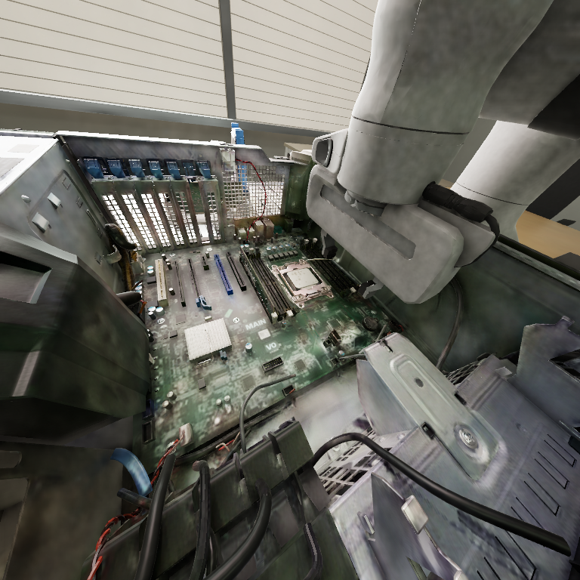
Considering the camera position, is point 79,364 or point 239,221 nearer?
point 79,364

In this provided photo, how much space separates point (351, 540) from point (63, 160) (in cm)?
36.9

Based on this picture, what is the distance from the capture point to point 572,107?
0.394 ft

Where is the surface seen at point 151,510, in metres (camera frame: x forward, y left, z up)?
(0.080, 0.061, -0.097)

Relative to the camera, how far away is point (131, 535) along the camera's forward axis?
0.247 feet

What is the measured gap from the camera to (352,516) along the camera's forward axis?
8.4 cm

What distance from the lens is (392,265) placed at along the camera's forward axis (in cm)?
17.6

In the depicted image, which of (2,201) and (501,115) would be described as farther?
(501,115)

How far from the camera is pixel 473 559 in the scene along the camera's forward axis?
79 mm

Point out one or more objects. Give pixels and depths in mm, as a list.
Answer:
- silver cpu chip (303,280): 296 mm

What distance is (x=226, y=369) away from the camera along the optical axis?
7.65 inches

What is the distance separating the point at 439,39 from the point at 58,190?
0.300 m

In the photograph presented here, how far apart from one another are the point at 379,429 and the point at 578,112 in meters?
0.261

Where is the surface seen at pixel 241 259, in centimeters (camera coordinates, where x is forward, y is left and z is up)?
(31.0, 8.3, 5.2)

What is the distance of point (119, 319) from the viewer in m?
0.142

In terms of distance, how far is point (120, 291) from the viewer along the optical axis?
0.730 ft

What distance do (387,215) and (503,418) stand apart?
0.555 ft

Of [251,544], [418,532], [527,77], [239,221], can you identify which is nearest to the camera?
[418,532]
